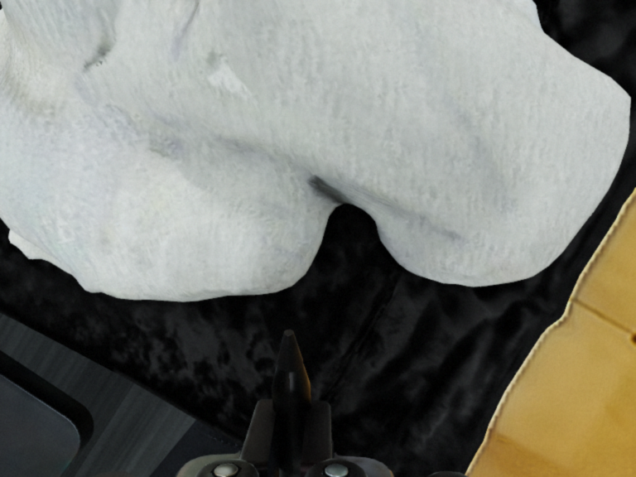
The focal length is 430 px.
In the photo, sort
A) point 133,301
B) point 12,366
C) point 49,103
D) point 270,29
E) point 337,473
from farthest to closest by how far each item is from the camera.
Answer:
point 12,366, point 133,301, point 49,103, point 270,29, point 337,473

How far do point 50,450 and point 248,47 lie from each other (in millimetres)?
314

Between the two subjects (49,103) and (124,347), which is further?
(124,347)

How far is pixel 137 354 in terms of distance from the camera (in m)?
0.212

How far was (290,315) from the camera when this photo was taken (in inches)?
8.22

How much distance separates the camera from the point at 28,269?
0.677ft

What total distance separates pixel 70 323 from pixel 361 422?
152 mm

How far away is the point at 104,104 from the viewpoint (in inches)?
6.11

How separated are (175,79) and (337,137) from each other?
0.058 metres

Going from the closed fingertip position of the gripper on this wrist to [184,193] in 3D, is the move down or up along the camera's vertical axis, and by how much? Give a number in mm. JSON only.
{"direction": "up", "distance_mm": 73}

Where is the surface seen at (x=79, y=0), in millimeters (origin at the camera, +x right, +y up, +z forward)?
(-77, 77, 139)

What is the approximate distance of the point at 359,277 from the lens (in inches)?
7.94

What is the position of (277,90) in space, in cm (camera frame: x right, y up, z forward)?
(-1.3, 4.8, 14.1)

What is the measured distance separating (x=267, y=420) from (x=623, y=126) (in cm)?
18.2

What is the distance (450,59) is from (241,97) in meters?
0.072

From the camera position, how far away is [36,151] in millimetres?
154

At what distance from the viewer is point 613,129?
0.176 meters

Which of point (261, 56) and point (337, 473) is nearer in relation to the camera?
point (337, 473)

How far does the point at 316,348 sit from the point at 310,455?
0.382 ft

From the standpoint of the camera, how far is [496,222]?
0.550 feet

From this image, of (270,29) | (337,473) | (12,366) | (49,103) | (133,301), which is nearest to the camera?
(337,473)

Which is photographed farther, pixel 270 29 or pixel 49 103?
pixel 49 103

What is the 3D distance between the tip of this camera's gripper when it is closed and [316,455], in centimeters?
3.6

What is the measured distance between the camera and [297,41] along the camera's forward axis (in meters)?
0.134

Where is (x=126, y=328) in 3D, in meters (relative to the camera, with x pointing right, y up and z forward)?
(-0.093, -0.044, 0.210)

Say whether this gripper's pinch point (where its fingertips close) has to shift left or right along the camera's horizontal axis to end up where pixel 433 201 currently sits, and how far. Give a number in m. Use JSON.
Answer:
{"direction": "right", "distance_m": 0.048}

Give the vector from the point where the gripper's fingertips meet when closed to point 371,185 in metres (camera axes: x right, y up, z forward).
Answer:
(0.026, 0.074, 0.027)
